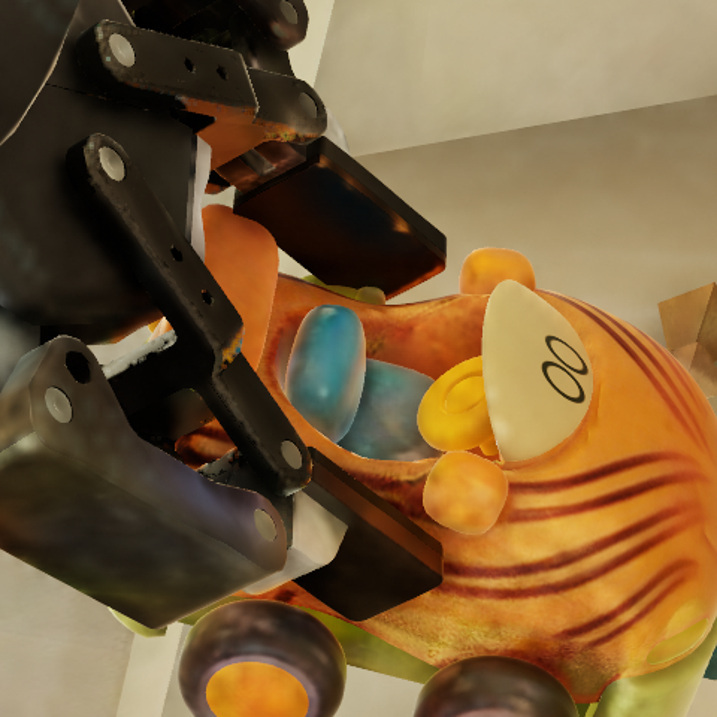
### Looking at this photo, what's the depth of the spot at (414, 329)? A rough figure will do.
I'd estimate 63 cm.

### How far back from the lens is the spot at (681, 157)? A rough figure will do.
About 95 cm.

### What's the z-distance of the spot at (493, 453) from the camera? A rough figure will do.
That's 62 cm.

